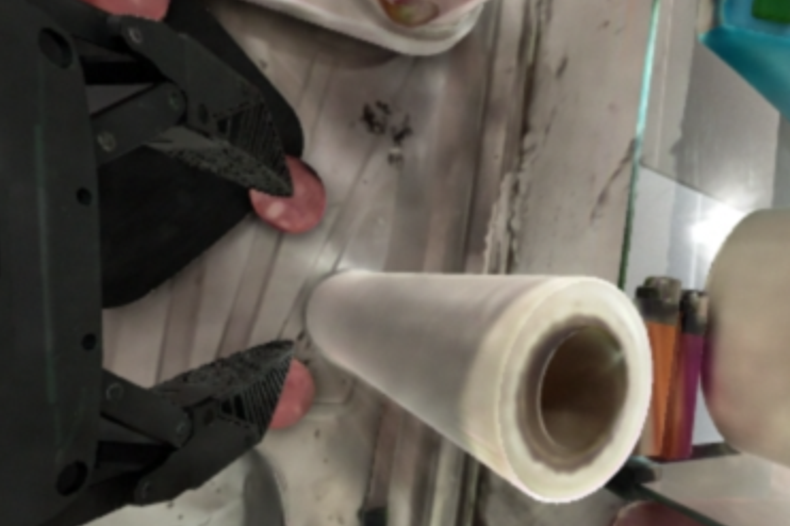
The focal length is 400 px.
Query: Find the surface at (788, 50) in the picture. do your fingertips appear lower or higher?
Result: In the picture, the fingertips appear lower than the surface at (788, 50).
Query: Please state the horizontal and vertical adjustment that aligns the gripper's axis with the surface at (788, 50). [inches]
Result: Move 9.5 inches right and 4.1 inches up.
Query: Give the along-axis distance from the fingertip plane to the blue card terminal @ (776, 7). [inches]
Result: 0.6 inches forward.
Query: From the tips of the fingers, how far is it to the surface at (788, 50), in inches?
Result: Close to 10.4 inches.
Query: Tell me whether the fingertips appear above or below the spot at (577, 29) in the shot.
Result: The fingertips appear below the spot at (577, 29) in the shot.
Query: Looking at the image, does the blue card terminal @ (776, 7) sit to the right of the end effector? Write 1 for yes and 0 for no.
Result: 1
